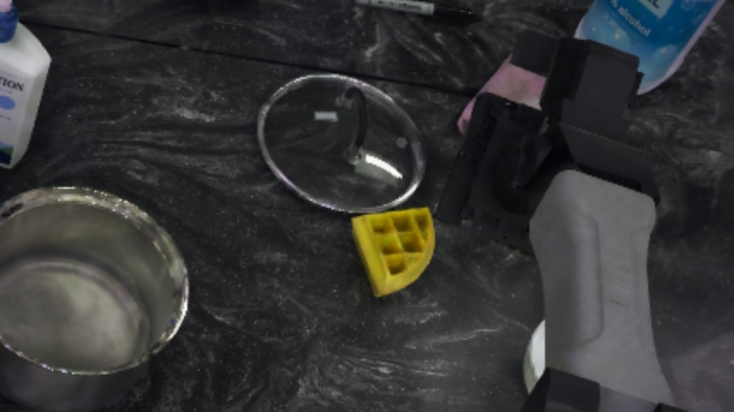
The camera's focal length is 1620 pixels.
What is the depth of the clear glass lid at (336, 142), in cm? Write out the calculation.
Real size ≈ 17.0 cm
Edges: (257, 116), (424, 172)
Size in pixels = √((424 − 257)² + (172 − 116)²) = 176 px
Distance from the camera = focal length × real size / size in pixels = 1620 × 17.0 / 176 = 156.5 cm
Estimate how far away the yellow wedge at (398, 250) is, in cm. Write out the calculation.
Real size ≈ 7.1 cm
Edges: (361, 257), (434, 245)
Size in pixels = √((434 − 361)² + (257 − 245)²) = 74 px
Distance from the camera = focal length × real size / size in pixels = 1620 × 7.1 / 74 = 155.4 cm
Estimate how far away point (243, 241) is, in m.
1.478
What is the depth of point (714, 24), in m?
1.856
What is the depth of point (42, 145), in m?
1.475
